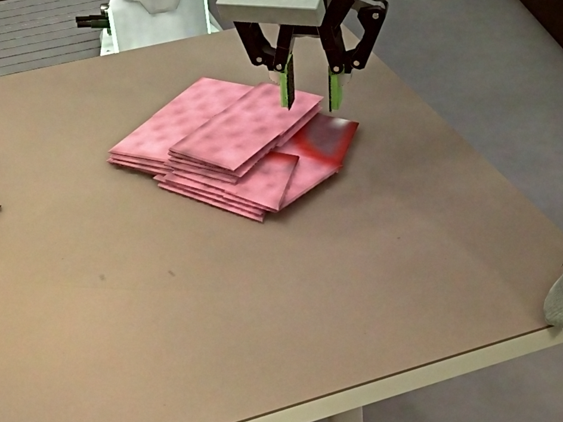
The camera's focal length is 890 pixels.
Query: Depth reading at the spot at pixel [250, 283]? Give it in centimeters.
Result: 71.6
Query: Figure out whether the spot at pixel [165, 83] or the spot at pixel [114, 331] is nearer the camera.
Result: spot at pixel [114, 331]
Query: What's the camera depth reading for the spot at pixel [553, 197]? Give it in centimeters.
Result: 228.2
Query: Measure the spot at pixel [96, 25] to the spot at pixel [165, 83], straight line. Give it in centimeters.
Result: 35.7
